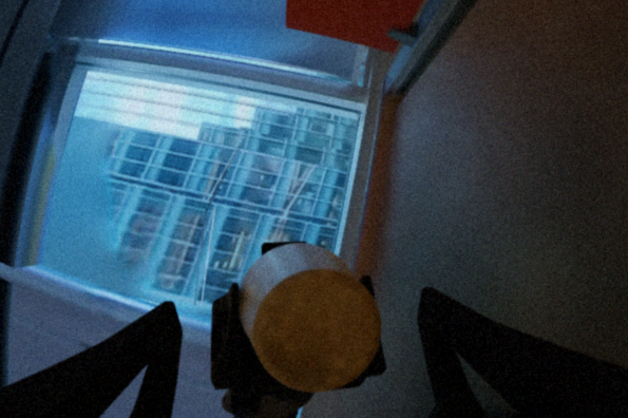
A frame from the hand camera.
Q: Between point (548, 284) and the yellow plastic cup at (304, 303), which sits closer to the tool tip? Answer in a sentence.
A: That's the yellow plastic cup at (304, 303).
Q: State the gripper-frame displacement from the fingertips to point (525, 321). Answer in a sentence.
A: Move 24.8 cm right, 18.4 cm down and 16.0 cm forward.
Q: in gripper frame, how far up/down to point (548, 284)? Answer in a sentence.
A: The up/down move of the end effector in its own frame that lines it up with point (548, 284) is 13.5 cm down.
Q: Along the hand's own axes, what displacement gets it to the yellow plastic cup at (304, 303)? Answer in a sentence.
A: Using the gripper's own axes, the move from the fingertips to the yellow plastic cup at (304, 303) is 0.4 cm right, 2.3 cm down and 3.1 cm forward.
